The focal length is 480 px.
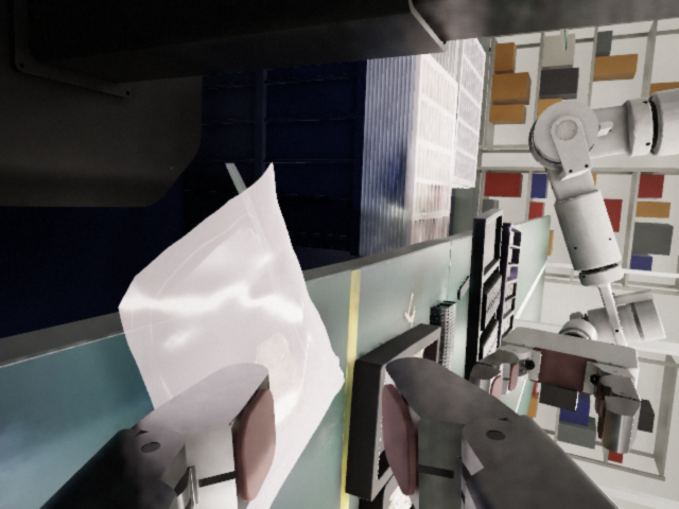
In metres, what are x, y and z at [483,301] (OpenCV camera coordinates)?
(0.272, 0.089, 0.898)

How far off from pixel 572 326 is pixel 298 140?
2.205ft

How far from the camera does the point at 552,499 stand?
0.333 feet

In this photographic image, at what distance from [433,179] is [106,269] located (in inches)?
29.73

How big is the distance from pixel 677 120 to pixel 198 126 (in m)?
0.781

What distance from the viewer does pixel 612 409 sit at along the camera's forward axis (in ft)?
1.345

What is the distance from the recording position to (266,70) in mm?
1086

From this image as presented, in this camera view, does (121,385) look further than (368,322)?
No

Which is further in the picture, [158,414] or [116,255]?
[116,255]

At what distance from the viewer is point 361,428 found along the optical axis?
424mm

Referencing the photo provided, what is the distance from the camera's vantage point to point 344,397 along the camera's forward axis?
16.30 inches

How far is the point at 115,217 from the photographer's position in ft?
3.465

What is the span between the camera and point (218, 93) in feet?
3.783

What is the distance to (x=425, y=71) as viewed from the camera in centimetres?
95.2

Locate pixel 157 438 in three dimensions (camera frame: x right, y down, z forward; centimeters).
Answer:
(-5.0, 5.1, 13.1)

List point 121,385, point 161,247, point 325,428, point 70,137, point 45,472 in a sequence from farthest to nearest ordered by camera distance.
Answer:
point 161,247 → point 70,137 → point 325,428 → point 121,385 → point 45,472

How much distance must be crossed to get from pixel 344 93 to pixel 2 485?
953 millimetres

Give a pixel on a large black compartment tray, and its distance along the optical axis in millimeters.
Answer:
(491, 250), 1035 millimeters
